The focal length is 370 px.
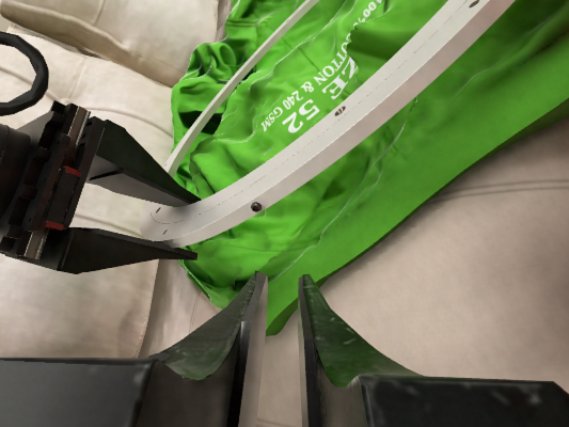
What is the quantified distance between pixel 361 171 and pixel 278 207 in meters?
0.092

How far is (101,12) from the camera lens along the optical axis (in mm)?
618

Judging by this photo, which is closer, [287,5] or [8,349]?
[8,349]

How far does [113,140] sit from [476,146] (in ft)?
0.759

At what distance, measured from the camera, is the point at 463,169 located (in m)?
0.259

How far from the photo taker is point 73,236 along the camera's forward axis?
0.184 metres

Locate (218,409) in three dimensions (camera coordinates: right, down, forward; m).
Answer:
(-0.012, 0.037, 0.070)

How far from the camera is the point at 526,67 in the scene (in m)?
0.255

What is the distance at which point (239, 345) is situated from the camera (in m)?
0.093

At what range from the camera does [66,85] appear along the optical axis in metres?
0.525

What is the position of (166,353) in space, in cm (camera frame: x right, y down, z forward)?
(-2.5, 2.9, 7.8)

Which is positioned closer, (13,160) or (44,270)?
(13,160)

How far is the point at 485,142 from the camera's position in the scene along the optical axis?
0.254m

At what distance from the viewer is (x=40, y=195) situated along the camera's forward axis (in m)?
0.175

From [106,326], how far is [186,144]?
9.31 inches

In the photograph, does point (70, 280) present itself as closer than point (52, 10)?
Yes

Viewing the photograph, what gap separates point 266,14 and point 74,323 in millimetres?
523

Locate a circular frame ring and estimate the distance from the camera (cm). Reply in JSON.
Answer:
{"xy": [357, 111], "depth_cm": 14.7}
